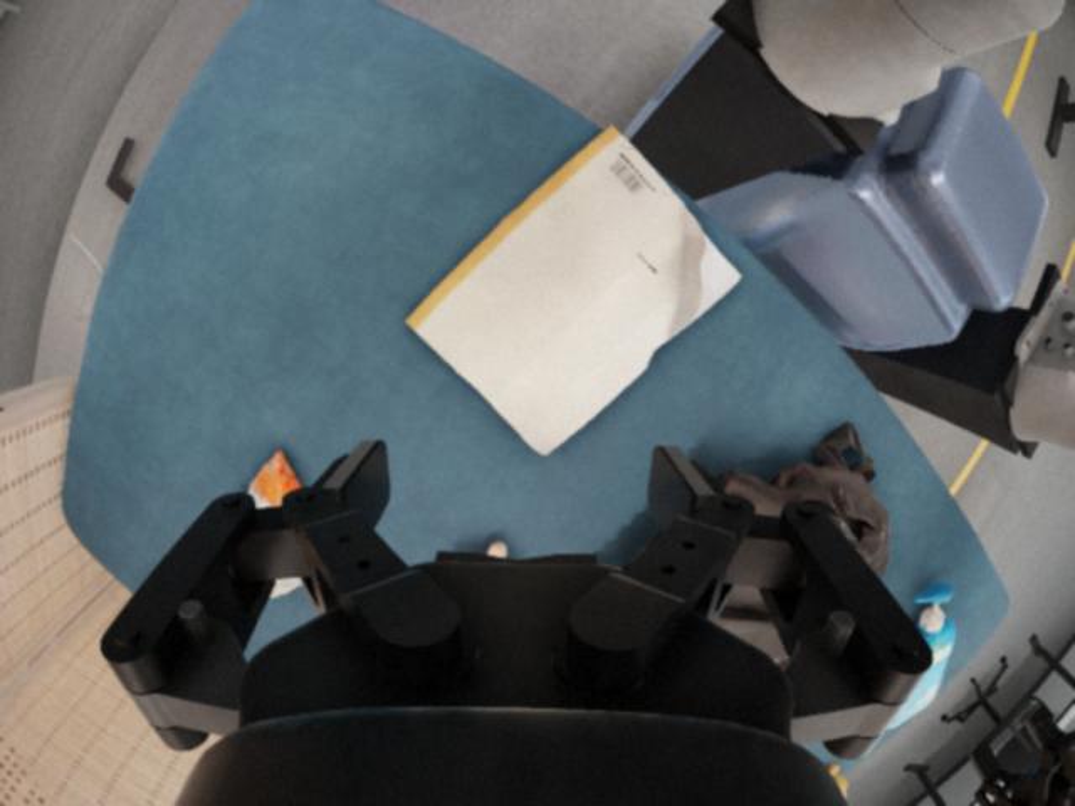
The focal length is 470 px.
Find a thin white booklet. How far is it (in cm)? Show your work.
Pixel: (553, 350)
Edges: (504, 218), (645, 367)
Size in pixels = sqrt((645 - 504)^2 + (367 - 218)^2) = 205 px
True size ≈ 14.8 cm
Distance from the camera = focal length * true size / size in pixels = 470 * 14.8 / 205 = 33.9 cm
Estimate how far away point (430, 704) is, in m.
0.051
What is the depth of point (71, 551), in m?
0.424
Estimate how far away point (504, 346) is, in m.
0.335
